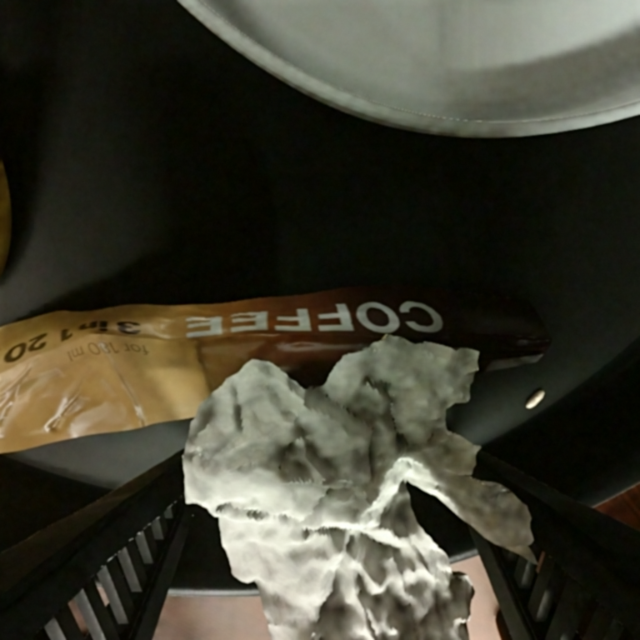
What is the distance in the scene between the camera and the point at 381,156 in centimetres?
7.0

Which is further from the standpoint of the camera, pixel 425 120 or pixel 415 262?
pixel 415 262

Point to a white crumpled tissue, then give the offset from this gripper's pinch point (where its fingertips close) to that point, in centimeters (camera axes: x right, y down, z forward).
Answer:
(352, 541), offset (0.7, 1.3, -1.7)

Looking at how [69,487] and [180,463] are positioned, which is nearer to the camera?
[180,463]

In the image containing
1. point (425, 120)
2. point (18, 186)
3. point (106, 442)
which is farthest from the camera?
point (106, 442)

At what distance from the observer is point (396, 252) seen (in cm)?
7.7

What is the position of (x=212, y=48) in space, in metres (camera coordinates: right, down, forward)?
(-0.026, -0.065, 0.063)

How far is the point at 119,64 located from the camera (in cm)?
6.3

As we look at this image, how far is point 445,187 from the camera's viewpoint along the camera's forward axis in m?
0.07

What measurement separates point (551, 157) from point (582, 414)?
8.2 centimetres

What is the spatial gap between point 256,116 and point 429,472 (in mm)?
100

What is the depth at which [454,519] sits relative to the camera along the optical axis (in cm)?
8.9

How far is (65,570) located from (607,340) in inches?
5.73

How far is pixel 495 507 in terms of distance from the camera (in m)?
0.05

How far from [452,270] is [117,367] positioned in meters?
0.10

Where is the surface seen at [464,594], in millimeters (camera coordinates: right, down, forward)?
(40, 77, 73)

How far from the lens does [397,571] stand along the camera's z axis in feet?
0.24

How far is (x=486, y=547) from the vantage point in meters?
0.07
